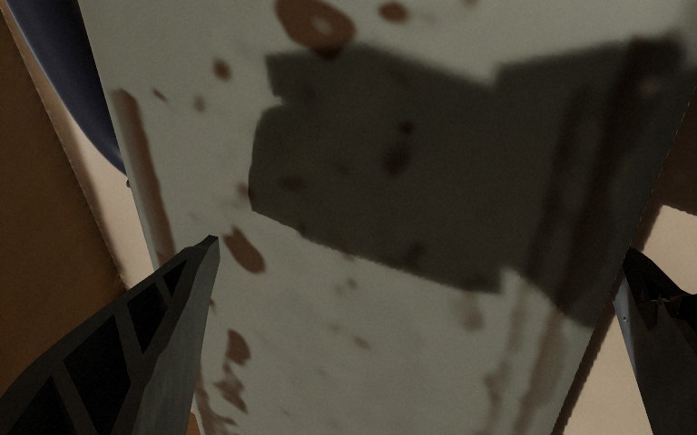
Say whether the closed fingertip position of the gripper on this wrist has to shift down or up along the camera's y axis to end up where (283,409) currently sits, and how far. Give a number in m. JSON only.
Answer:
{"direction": "down", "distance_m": 0.040}

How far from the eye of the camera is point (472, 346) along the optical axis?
0.137 metres

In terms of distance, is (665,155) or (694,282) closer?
(665,155)

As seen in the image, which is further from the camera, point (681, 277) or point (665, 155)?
point (681, 277)

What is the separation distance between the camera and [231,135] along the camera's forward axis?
13.2cm

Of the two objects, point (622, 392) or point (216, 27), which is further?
point (622, 392)

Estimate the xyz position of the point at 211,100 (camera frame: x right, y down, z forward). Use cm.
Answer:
(-2.1, -1.8, 12.8)

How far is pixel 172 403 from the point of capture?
0.110m

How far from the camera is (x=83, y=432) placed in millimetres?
93

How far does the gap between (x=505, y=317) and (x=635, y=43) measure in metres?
0.054

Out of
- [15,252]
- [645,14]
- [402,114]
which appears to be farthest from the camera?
[15,252]

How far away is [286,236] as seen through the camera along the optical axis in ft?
0.473

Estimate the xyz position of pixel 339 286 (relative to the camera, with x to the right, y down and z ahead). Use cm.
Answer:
(-0.2, 1.2, 14.6)

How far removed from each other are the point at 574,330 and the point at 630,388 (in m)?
0.082

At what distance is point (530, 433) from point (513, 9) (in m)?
0.085

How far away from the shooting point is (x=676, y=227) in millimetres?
147

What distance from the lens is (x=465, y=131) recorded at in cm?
10.5

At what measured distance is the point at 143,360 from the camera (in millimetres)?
103

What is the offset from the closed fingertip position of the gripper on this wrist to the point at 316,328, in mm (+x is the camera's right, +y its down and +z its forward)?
(-16, 16, 24)

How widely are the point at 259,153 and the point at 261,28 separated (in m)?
0.025

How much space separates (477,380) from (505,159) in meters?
0.052

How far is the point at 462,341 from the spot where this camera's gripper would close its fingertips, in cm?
1.8

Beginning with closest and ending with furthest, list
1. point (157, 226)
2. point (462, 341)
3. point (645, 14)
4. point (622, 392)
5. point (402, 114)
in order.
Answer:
1. point (645, 14)
2. point (402, 114)
3. point (462, 341)
4. point (157, 226)
5. point (622, 392)

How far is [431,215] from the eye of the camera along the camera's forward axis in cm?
12.0

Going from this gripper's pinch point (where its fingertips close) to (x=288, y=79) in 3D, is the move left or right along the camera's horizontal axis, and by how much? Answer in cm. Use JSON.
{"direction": "left", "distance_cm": 1.9}

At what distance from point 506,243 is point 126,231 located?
0.179 metres

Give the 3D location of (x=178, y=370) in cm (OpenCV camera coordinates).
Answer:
(-2.3, 2.1, 11.2)
